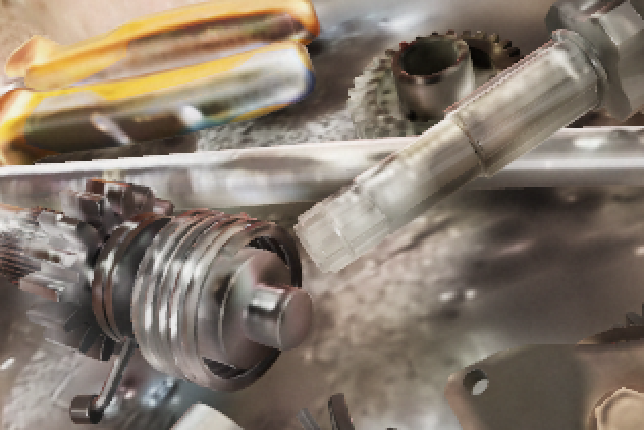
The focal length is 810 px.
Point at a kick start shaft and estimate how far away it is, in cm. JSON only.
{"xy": [86, 270], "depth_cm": 20.2}
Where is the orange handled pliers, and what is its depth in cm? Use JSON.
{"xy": [131, 90], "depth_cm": 28.1}
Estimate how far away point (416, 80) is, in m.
0.239
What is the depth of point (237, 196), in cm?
24.1
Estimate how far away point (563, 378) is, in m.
0.151
